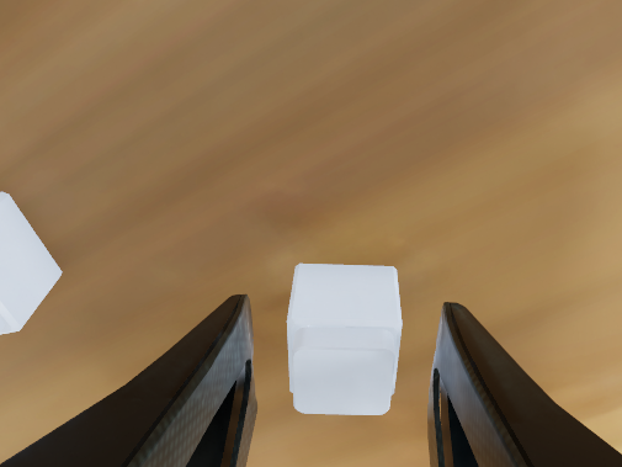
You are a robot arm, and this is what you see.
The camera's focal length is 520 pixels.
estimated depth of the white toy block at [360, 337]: 8.9 centimeters
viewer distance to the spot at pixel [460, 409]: 7.6 centimeters
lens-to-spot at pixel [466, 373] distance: 7.2 centimeters
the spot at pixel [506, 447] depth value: 5.6 centimeters
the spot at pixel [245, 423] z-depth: 9.4 centimeters
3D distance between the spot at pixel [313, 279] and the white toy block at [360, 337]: 1.6 centimeters
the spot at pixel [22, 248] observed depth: 10.0 centimeters
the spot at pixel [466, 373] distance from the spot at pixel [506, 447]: 1.7 centimeters
